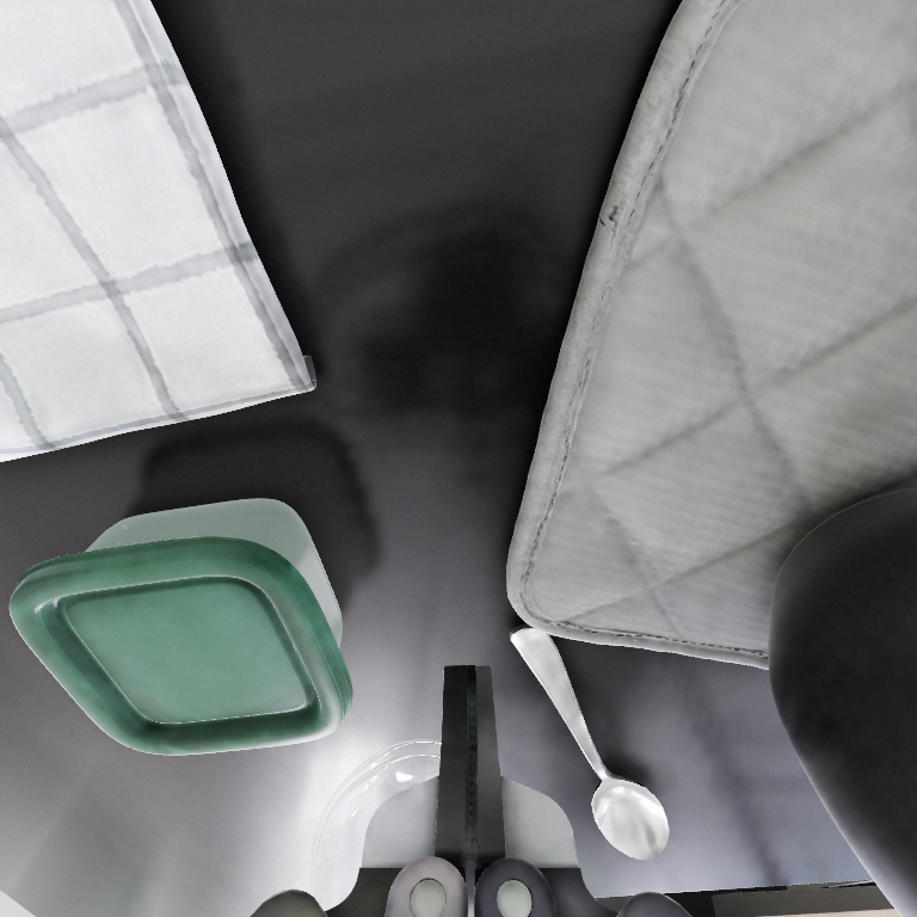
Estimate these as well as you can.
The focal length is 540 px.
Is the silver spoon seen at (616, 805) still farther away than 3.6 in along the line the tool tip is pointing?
No

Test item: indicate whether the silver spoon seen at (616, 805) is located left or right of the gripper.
Right

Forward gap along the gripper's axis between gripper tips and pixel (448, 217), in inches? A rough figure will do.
3 in

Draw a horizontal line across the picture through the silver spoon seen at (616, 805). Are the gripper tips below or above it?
Above

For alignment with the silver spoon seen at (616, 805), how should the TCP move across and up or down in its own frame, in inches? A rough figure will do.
3 in right / 7 in down

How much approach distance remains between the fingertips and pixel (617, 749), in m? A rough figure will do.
0.08 m

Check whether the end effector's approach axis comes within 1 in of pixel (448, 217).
No

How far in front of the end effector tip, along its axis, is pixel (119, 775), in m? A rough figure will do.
0.08 m

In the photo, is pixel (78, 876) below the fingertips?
Yes

